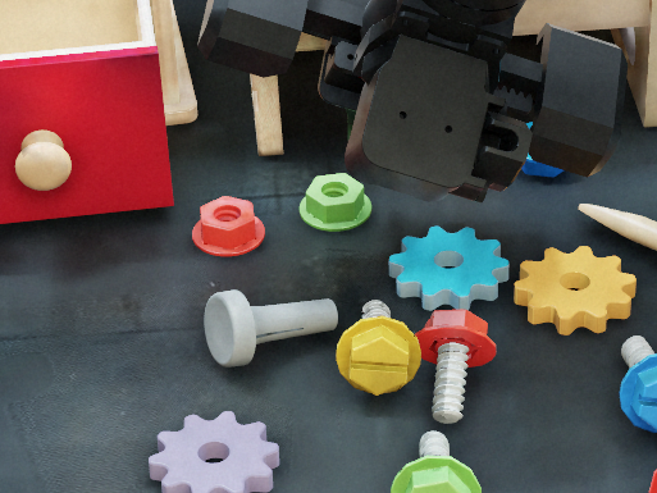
(1) Looking at this photo, is the red nut at pixel column 224, row 215 or the purple gear at pixel column 200, row 479 farther from where the picture was taken?
Solution: red nut
(2) Tell me how far into the scene the green headed bolt at pixel column 424, row 487 sits, measured from the camera. (Unit: cm)
Solution: 92.2
(3) What's the z-distance of pixel column 602, row 281 from the camera? (Unit: cm)
Solution: 105.7
(4) I need to know which is nearer the camera, the blue headed bolt at pixel column 655, row 378 or pixel column 370, row 204.
Solution: blue headed bolt at pixel column 655, row 378
(5) what depth is the nail at pixel column 229, row 310 at
(Unit: cm)
Solution: 101.1
(6) Estimate the camera's range to the wooden box at pixel column 1, row 59. (Unit: cm)
Solution: 106.2
